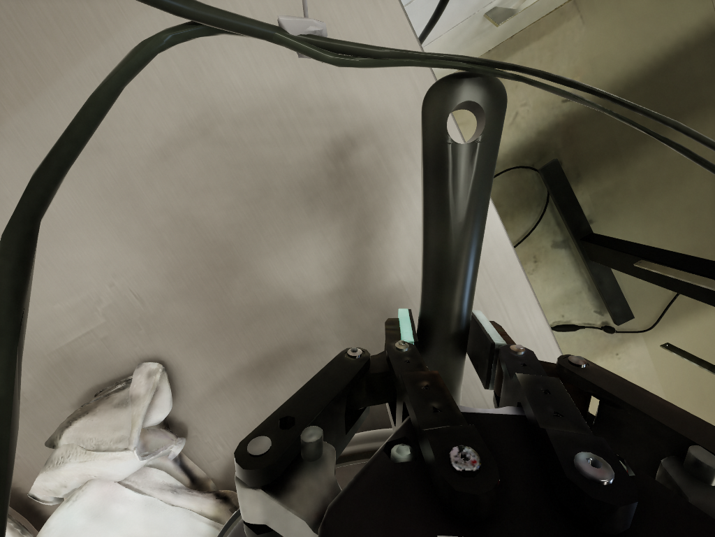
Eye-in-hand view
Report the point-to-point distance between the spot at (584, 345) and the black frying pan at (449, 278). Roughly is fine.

136 cm

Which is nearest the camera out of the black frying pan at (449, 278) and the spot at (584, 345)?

the black frying pan at (449, 278)

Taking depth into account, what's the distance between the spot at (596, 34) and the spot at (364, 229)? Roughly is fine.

122 cm

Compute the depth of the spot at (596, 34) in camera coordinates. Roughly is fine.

94 cm

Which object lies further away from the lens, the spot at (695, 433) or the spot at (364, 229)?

the spot at (364, 229)

